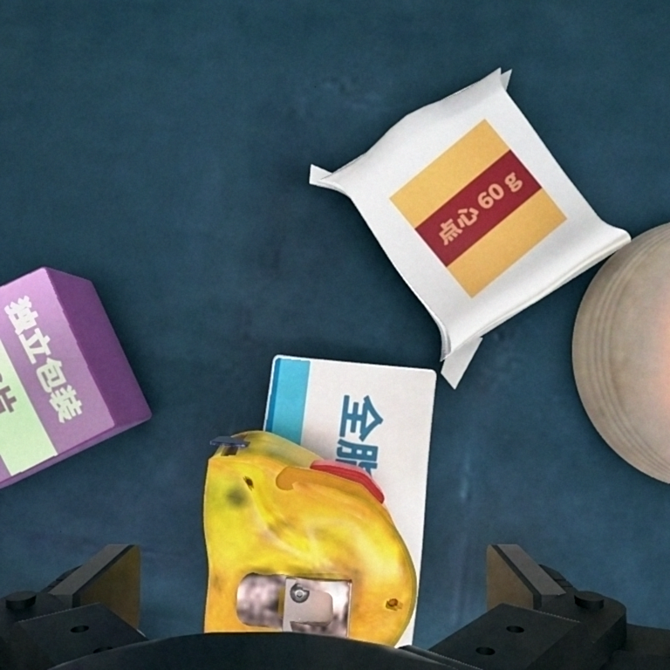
Need the closer of the spot at x=265, y=521 and the spot at x=329, y=342 to the camera.
Answer: the spot at x=265, y=521
camera to the white packaged snack near x=444, y=185 distance pls
(in cm) A rough figure will do. Write numbers in words.
Answer: twenty-five centimetres
I want to know how far the spot at x=237, y=379 is from the camera. (in cm) A rough figure will do. Write numbers in words.
Answer: twenty-eight centimetres
If I drew a straight line from the white packaged snack near x=444, y=185 to the spot at x=385, y=642, how long would it be? (in cm) A rough figure will do. Write numbers in words.
Answer: seventeen centimetres
What's the distance between the spot at x=516, y=199 and the spot at x=550, y=320? (in cm) A rough figure will do. Write numbers in words.
Answer: six centimetres
So how far away from us is the spot at x=550, y=320 in this picture? (in cm) A rough figure will do. Write numbers in words.
Answer: twenty-eight centimetres
What depth does the camera see the spot at x=516, y=199 at? (in cm) A rough figure will do. Write numbers in words.
Answer: twenty-five centimetres
the depth at the spot at x=40, y=641? (in cm) A rough figure will do. Write numbers in words.
Answer: nine centimetres
